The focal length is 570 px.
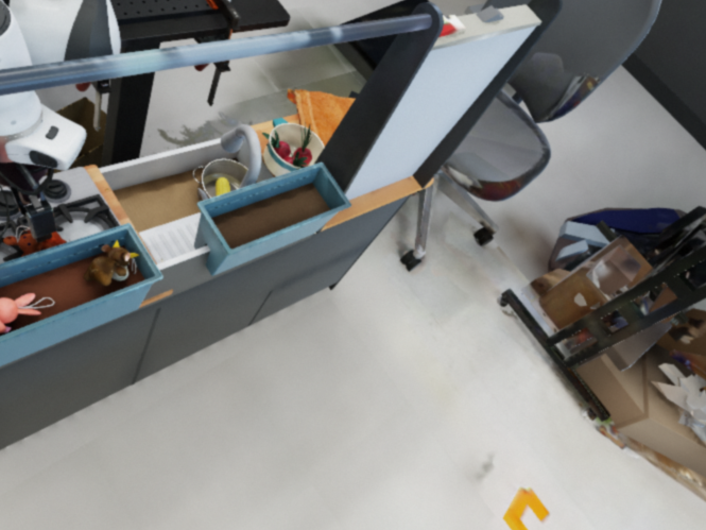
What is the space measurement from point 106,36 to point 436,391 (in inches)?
56.20

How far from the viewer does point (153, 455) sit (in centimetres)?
137.4

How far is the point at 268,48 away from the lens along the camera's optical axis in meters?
0.633

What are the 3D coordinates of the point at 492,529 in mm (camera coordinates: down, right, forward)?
(753, 396, 1646)

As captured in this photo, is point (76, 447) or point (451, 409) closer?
point (76, 447)

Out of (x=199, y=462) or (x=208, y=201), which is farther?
(x=199, y=462)

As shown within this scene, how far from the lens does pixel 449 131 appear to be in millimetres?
1266

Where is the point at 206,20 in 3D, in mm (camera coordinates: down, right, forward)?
(-497, -298, 1150)

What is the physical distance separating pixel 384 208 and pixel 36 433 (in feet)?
3.145

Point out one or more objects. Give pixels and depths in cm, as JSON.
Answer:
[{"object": "brown plush toy", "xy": [116, 260], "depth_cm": 79.4}, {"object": "pink plush toy", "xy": [6, 309], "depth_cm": 70.4}, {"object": "teal planter", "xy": [289, 217], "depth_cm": 101.0}, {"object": "faucet spout", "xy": [238, 136], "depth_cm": 98.6}]

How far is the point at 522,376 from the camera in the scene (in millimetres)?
1984

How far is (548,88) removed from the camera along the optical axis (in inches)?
69.54

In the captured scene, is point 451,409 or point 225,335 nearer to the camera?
point 225,335

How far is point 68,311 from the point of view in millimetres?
730

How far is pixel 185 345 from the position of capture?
1.372 m

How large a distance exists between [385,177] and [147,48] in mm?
578

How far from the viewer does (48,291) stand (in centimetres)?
76.5

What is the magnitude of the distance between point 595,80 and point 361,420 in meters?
1.180
